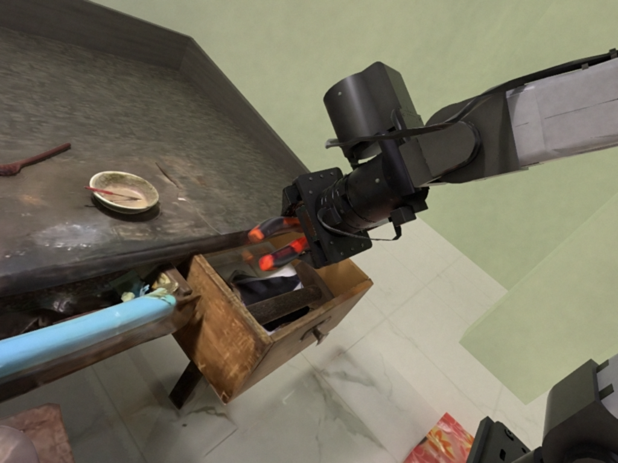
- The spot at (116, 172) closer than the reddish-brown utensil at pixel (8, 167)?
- no
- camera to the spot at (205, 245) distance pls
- 45.1 centimetres
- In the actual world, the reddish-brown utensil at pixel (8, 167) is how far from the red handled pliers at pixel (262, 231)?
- 26.0 centimetres
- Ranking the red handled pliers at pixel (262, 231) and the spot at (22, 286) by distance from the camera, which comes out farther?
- the red handled pliers at pixel (262, 231)
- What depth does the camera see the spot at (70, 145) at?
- 44.0 centimetres
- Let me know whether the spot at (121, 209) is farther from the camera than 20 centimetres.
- yes
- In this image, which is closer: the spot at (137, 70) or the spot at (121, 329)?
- the spot at (121, 329)
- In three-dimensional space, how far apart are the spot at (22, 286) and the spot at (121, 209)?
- 11.4 centimetres
